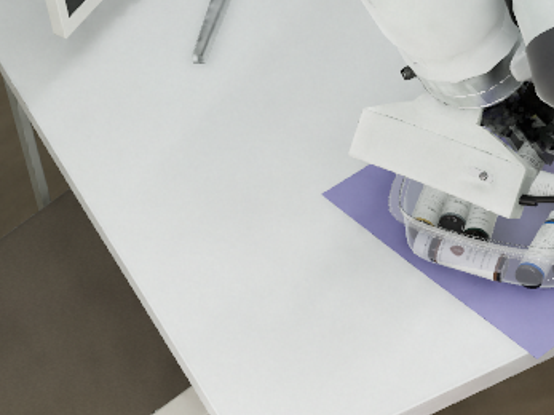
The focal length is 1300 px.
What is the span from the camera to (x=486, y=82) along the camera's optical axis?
86.7 cm

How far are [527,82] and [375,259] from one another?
25.2 cm

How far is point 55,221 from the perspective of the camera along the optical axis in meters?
1.565

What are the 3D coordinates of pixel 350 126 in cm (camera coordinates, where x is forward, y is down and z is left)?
(123.5, -7.6, -6.9)

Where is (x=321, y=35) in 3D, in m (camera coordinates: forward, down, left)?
(1.340, -0.176, -0.046)

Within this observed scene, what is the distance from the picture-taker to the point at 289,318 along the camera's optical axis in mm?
1067

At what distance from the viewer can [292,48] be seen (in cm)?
132.8

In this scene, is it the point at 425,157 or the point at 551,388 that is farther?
the point at 551,388

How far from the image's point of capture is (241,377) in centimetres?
102.6

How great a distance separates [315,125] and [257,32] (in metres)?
0.162

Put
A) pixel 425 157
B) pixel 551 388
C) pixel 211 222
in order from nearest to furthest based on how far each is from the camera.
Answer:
pixel 425 157
pixel 211 222
pixel 551 388

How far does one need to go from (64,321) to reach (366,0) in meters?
0.757

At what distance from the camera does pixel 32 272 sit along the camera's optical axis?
1506mm

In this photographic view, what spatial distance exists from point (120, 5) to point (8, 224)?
0.922 m

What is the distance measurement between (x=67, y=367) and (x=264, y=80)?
1.251ft

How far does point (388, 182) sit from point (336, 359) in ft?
0.683

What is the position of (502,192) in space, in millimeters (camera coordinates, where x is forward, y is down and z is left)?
(875, -10, -151)

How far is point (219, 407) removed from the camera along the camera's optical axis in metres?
1.005

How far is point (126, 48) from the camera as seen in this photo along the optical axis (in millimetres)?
1346

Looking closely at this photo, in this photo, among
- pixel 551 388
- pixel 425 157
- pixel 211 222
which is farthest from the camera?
pixel 551 388

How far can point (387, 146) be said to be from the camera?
0.922 metres
